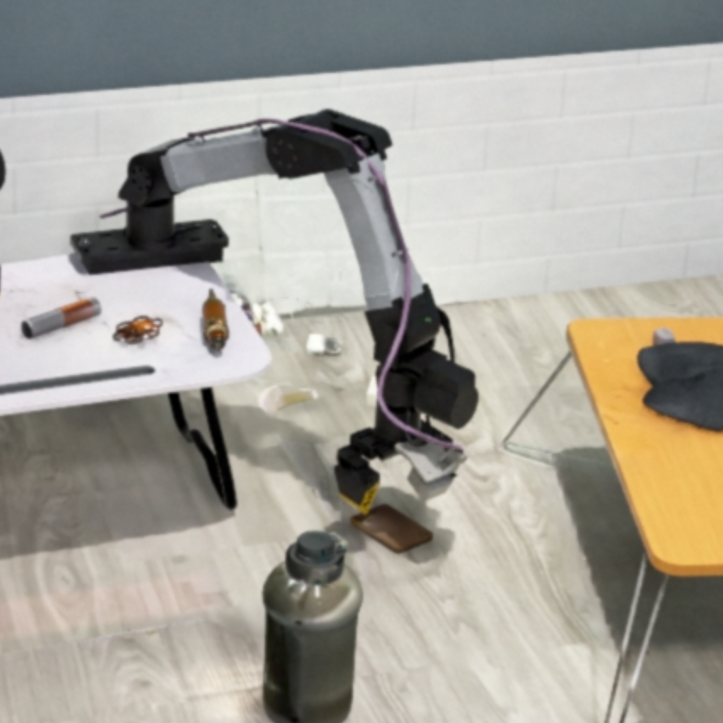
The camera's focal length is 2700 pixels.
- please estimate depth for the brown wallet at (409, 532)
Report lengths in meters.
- 3.43m.
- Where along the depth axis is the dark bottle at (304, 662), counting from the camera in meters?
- 3.00m.
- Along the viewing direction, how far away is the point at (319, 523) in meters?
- 3.46m.
